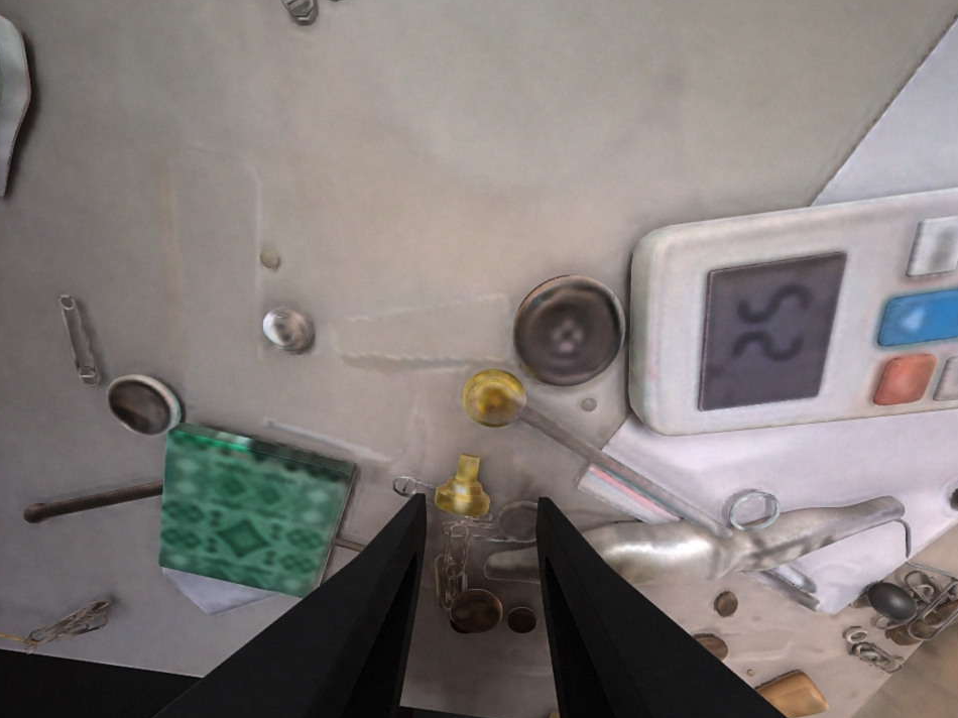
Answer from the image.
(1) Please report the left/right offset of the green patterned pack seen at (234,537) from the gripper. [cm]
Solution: left 9 cm
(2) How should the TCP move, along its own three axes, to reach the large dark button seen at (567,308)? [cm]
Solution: right 2 cm, then up 6 cm, then forward 1 cm
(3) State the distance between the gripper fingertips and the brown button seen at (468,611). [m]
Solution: 0.06 m
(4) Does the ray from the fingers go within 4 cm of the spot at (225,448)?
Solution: no
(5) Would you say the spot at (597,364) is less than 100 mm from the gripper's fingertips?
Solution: yes
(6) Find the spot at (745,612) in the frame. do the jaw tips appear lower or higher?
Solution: higher
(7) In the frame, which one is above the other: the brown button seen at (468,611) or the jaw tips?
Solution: the jaw tips
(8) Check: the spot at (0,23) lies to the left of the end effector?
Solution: yes
